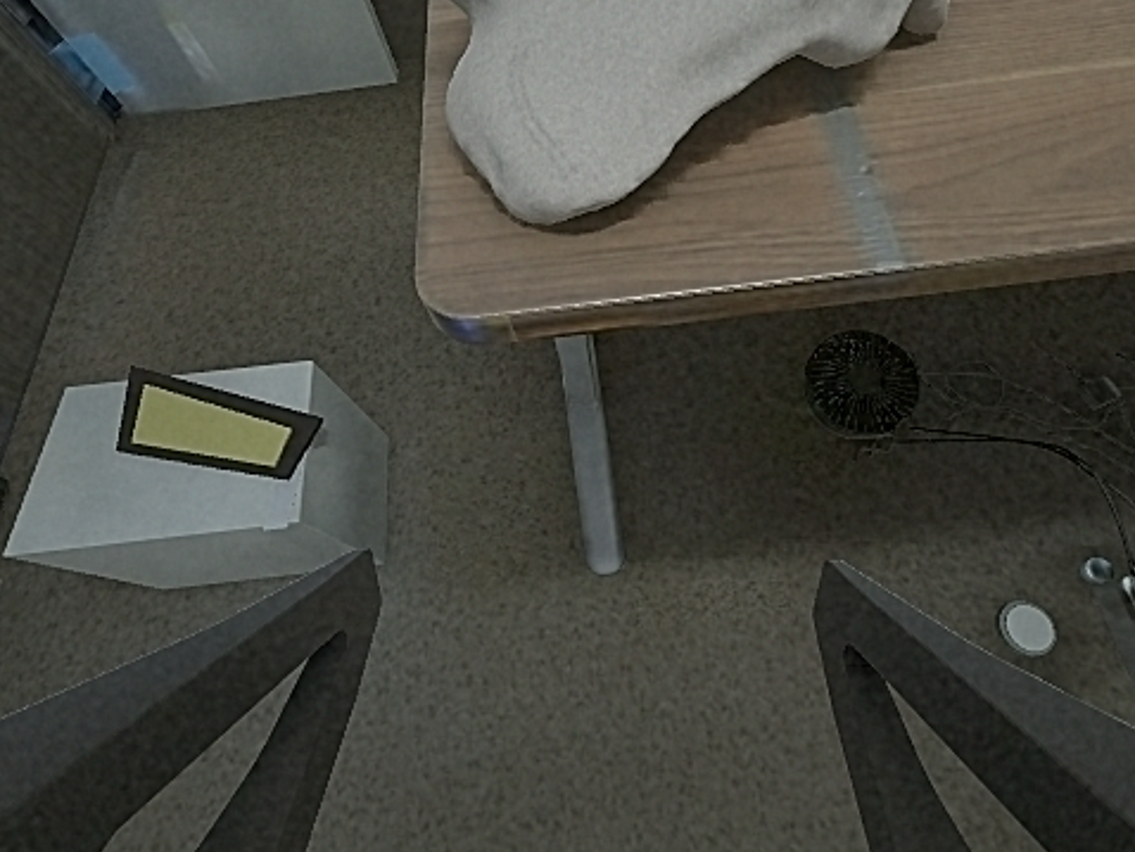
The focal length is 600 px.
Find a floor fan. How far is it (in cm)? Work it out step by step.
Position in the image: (851, 397)
Opposite edges: (803, 384), (921, 384)
Span in pixels = 921 - 803 = 118 px
Physical span ≈ 21.3 cm
Depth = focal length × physical span / span in pixels = 600 × 21.3 / 118 = 108.3 cm
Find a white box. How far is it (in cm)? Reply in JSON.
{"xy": [122, 482], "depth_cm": 87.2}
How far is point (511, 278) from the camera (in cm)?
28.4
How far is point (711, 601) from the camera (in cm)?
105.2
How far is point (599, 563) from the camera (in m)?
1.056
